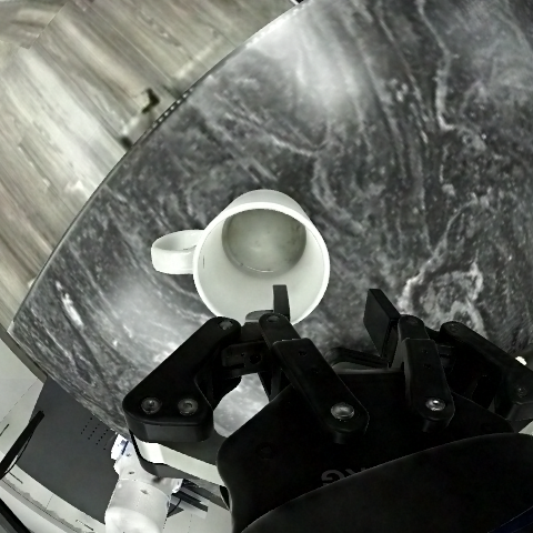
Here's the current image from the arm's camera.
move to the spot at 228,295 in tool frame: left 6.0 centimeters, down 1.8 centimeters, forward 4.6 centimeters
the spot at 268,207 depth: 16.9 centimeters
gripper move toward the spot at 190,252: left 8.0 centimeters, up 1.8 centimeters, forward 3.1 centimeters
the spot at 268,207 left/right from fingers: left 3.1 centimeters
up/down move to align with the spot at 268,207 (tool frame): up 4.8 centimeters
